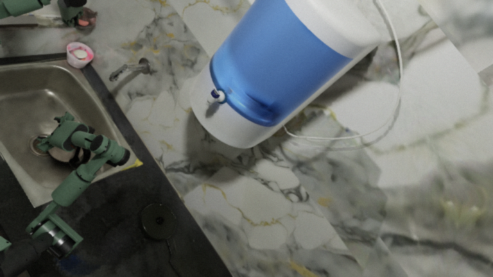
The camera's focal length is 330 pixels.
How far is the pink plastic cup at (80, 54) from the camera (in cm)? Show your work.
Actual size ≈ 12.4 cm
Opposite edges: (80, 42), (80, 67)
Size in pixels = 67 - 42 = 25 px
Distance from the camera = focal length × actual size / size in pixels = 330 × 12.4 / 25 = 163.7 cm
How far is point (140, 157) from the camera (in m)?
1.526
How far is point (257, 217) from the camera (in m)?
1.312
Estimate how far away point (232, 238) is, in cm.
142.8
